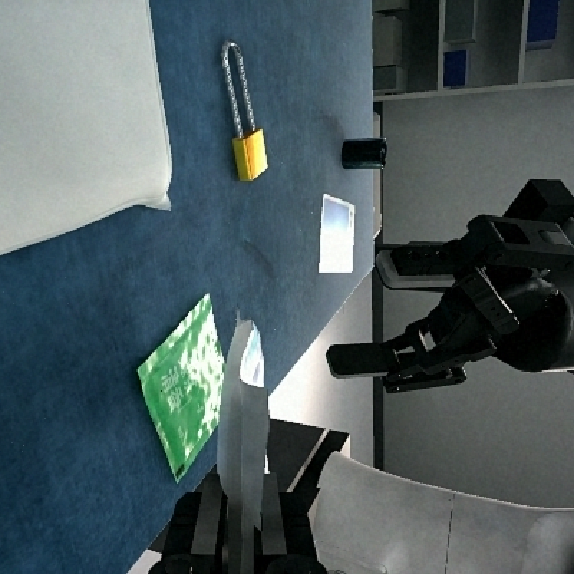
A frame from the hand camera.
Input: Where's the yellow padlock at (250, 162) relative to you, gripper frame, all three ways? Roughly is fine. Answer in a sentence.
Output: Along the gripper's own axes, the yellow padlock at (250, 162) is offset from the fingertips by 0 centimeters right, 11 centimeters up and 29 centimeters forward.
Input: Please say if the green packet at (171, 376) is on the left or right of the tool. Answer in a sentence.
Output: To line up with the green packet at (171, 376), the gripper must shift left.
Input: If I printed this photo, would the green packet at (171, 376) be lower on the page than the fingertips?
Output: No.
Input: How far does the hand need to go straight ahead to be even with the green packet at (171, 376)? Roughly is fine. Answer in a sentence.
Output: In the gripper's forward direction, the gap from the tips to the green packet at (171, 376) measures 20 centimeters.
